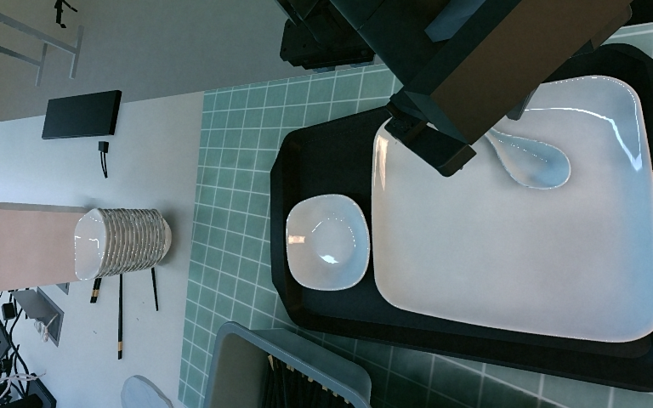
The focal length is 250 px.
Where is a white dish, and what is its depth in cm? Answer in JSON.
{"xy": [327, 229], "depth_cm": 36.8}
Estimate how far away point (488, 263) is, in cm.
26.7
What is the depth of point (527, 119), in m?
0.26
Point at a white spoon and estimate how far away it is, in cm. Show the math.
Position in the image: (525, 160)
Edges: (519, 182), (531, 139)
Span in the image = sqrt((531 - 519)^2 + (182 - 139)^2) = 45 px
True span ≈ 4.4 cm
Depth = focal length * true span / span in the image = 250 * 4.4 / 45 = 24.4 cm
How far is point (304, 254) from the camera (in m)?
0.37
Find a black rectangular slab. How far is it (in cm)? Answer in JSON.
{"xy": [99, 116], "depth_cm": 78.2}
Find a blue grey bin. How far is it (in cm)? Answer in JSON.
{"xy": [235, 361], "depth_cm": 35.6}
